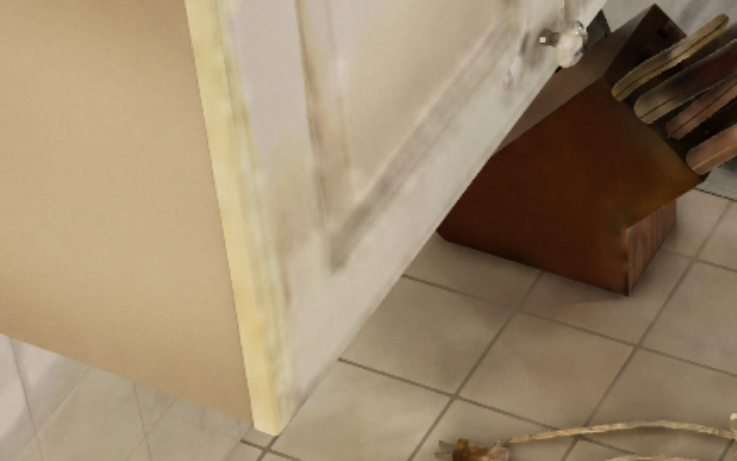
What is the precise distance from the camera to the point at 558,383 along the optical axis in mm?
2131

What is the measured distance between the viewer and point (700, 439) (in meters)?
2.070

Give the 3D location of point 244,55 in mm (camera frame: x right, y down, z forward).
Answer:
(-62, -88, 1315)

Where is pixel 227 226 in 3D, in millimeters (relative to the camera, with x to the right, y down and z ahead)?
(-74, -2, 1382)

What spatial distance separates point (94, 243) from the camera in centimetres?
145.5

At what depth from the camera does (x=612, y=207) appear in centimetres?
213.6

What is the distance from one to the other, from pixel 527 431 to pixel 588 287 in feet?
0.563

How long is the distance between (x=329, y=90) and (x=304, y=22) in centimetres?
5.5

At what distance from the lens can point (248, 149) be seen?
1349 millimetres

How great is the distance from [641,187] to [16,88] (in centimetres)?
81.4

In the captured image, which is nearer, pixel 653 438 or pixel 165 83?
pixel 165 83

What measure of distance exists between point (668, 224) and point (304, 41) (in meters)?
0.911

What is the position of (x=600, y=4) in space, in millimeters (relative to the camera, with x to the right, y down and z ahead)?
(153, -149, 1734)

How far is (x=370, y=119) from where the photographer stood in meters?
1.464

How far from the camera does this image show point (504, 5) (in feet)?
5.261

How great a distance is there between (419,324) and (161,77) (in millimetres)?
892

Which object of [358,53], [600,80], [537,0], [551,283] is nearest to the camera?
[358,53]

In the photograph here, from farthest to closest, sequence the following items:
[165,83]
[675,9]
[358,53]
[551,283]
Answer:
[675,9], [551,283], [358,53], [165,83]

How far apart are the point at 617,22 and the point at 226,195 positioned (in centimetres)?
93.8

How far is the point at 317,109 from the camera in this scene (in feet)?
4.640

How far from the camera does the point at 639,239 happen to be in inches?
85.85

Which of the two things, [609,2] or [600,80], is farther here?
[609,2]

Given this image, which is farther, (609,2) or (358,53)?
(609,2)
